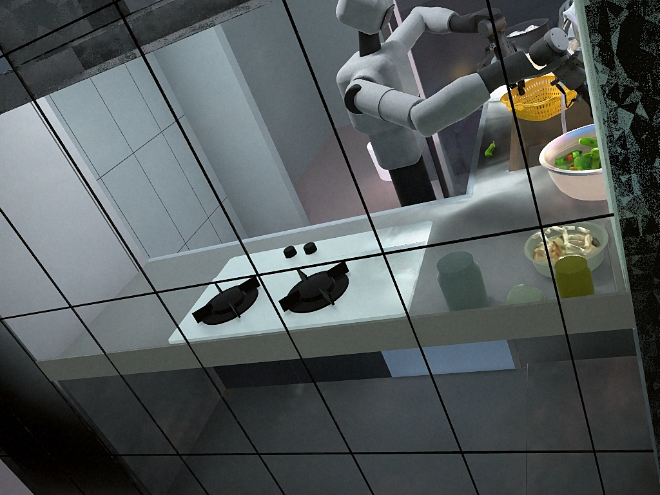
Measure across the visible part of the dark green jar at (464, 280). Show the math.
True size ≈ 8.9 cm
Endpoints: (440, 288), (482, 275)
Size in the image = √((482 − 440)² + (288 − 275)²) = 44 px
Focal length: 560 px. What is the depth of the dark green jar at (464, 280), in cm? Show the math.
Depth = focal length × true size ÷ size in the image = 560 × 8.9 ÷ 44 = 113.3 cm
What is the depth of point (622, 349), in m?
1.814
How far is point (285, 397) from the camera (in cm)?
228.6
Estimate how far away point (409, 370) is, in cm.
211.0
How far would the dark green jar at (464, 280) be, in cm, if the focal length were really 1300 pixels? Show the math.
Depth = focal length × true size ÷ size in the image = 1300 × 8.9 ÷ 44 = 263.0 cm
